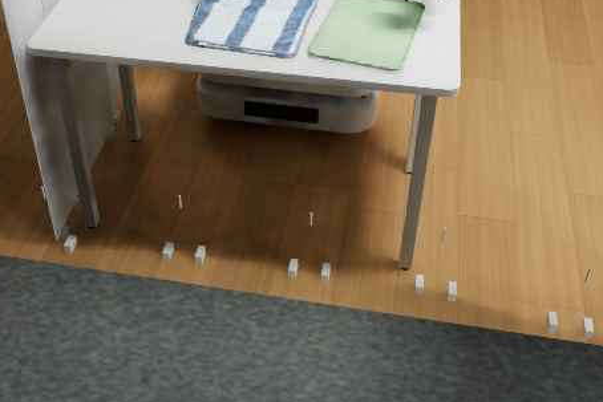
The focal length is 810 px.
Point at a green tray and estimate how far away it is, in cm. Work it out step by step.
Location: (371, 33)
Edges: (322, 21), (414, 38)
Apparent size = sqrt((414 - 322)^2 + (38 - 21)^2) = 94 px
Real size: about 26.5 cm
Distance = focal length * real size / apparent size = 810 * 26.5 / 94 = 228.4 cm
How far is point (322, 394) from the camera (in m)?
2.223
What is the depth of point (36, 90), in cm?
238.3
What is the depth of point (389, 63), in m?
2.168
